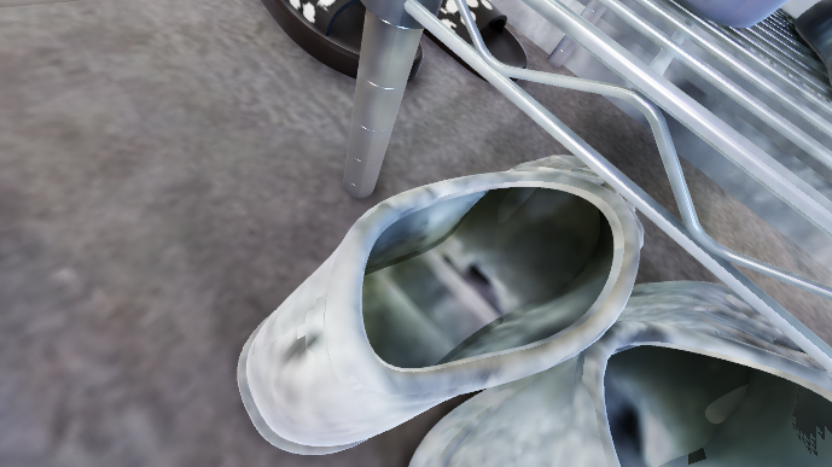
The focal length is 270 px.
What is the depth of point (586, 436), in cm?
8.0
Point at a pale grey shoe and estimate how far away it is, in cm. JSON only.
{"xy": [525, 281], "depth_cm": 16.7}
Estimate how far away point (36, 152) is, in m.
0.148
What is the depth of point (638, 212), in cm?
28.3
